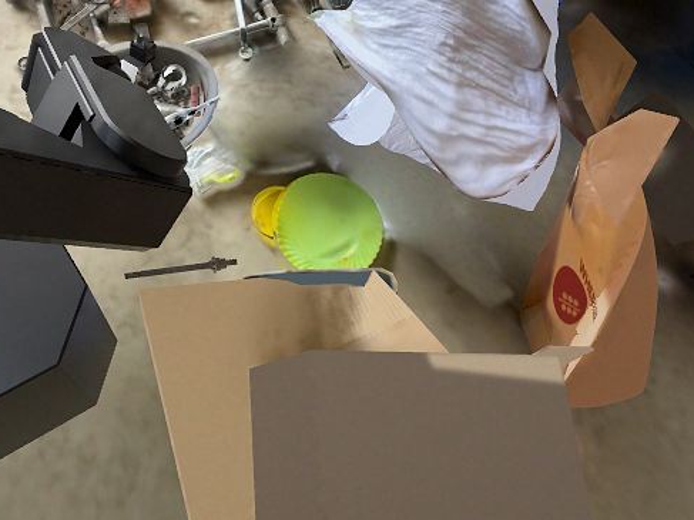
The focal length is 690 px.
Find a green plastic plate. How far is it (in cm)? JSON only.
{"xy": [307, 232], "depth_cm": 104.3}
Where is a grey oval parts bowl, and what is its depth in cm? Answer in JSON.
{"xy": [210, 90], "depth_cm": 101.1}
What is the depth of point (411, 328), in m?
0.778
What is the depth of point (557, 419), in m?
0.774
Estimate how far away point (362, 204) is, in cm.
107.0
